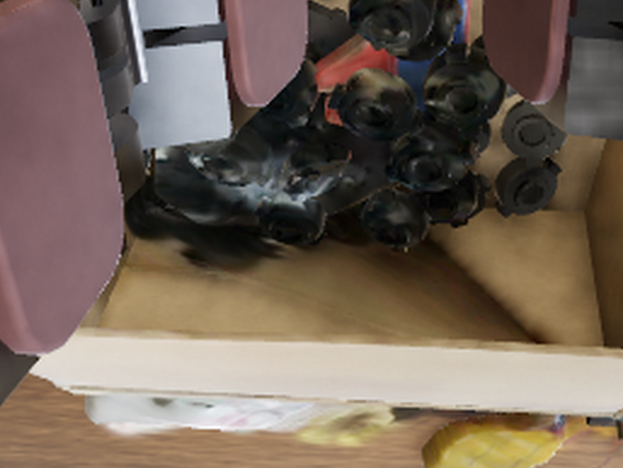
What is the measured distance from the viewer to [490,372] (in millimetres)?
282

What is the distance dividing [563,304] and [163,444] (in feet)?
1.707

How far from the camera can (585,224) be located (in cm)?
44.1

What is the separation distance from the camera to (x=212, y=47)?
10.5 cm

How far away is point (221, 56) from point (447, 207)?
0.293m

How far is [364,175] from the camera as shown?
42.3 cm

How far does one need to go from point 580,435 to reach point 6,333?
71.0 cm

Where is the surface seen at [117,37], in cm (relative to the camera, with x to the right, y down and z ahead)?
(-2.4, -2.5, 9.4)

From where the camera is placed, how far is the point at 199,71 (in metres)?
0.107

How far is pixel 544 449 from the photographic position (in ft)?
2.243

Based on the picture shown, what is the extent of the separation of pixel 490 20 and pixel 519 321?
302 millimetres

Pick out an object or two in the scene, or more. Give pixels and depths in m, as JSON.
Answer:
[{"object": "yellow rag", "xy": [493, 444], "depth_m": 0.692}]

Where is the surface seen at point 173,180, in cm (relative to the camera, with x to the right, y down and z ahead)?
(-7.7, -3.1, 42.2)

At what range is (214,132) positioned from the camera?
0.367ft

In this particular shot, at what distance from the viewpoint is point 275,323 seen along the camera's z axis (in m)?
0.415
